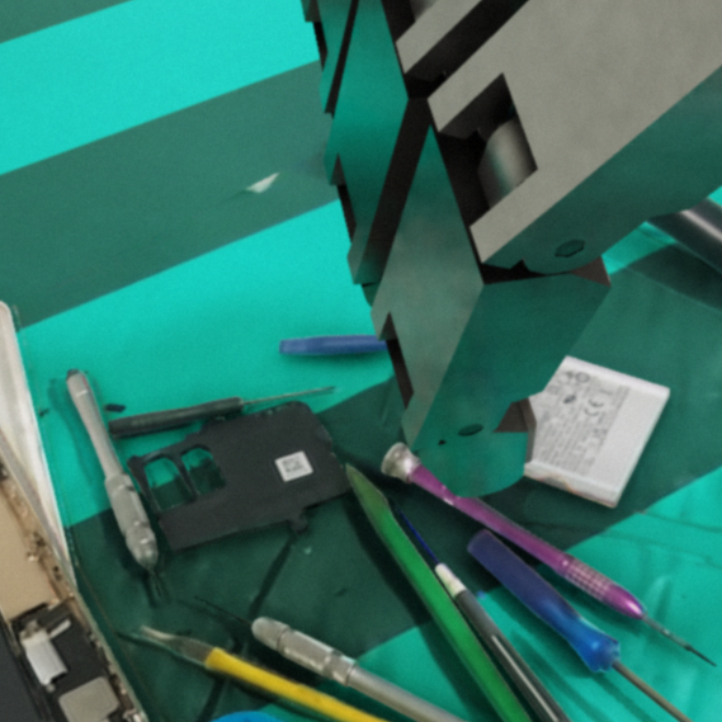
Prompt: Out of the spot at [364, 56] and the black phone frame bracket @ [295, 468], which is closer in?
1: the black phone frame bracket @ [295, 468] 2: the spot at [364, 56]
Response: 2: the spot at [364, 56]

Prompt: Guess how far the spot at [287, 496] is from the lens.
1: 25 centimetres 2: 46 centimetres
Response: 2: 46 centimetres

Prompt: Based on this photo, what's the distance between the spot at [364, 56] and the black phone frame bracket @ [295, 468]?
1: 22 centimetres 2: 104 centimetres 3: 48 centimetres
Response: 1: 22 centimetres

